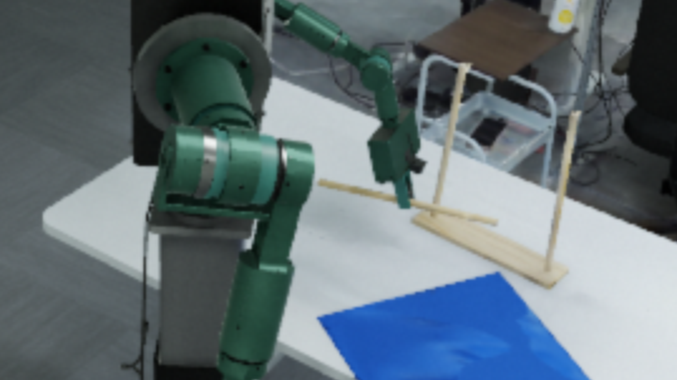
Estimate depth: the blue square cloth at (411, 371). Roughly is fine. about 8 feet
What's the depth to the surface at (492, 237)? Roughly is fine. about 10 feet
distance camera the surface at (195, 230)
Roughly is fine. about 7 feet
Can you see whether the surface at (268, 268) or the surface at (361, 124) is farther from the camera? the surface at (361, 124)
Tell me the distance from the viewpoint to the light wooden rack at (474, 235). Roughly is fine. about 10 feet
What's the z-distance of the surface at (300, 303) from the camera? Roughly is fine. about 9 feet
